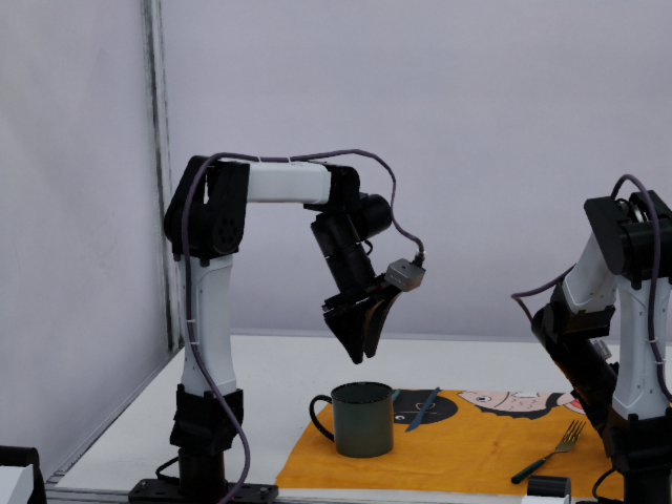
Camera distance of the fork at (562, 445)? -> About 361 cm.
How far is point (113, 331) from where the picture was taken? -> About 403 cm.
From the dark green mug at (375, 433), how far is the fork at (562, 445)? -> About 27 cm.
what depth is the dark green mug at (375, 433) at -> About 360 cm.
